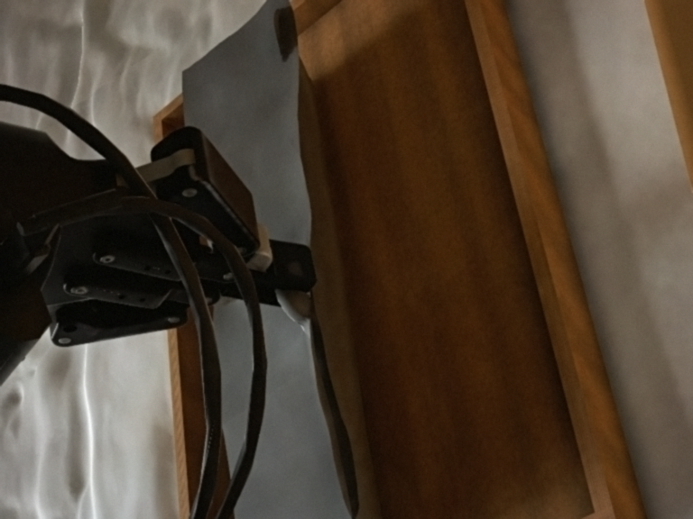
(1) Looking from the camera, how much further away is the wooden tray wall at 520,113 than the surface at 110,159 (cm)? No need to be exact. Answer in a sentence.
Solution: Depth difference is 20 cm.
(2) please estimate depth for the surface at 472,255
Answer in cm. No need to be exact. Answer in a sentence.
Solution: It's roughly 60 cm from the lens.
(3) Next: the surface at 556,385 or the surface at 358,343, which is closer to the camera? Answer in a sentence.
Solution: Pretty sure it's the surface at 556,385.
